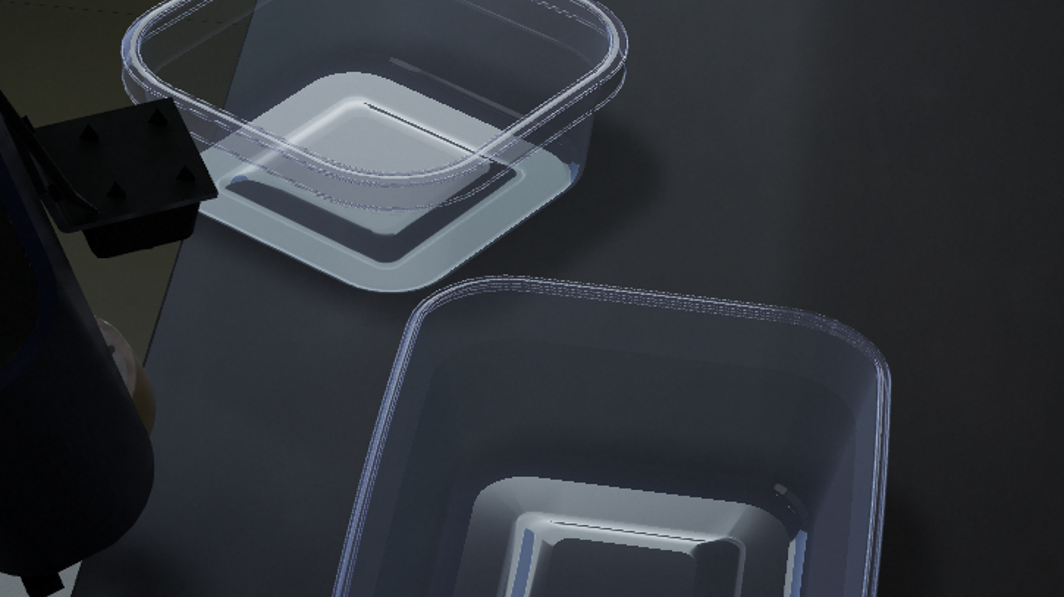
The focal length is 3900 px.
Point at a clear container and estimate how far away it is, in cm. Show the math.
Position in the image: (364, 141)
Edge pixels: (161, 1), (572, 187)
Span in pixels = √((572 - 161)² + (187 - 1)²) = 451 px
True span ≈ 12.9 cm
Distance = focal length · true span / span in pixels = 3900 · 12.9 / 451 = 111.6 cm
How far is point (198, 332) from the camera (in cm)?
106.6
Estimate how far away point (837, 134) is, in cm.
115.6
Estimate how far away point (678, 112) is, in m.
1.164
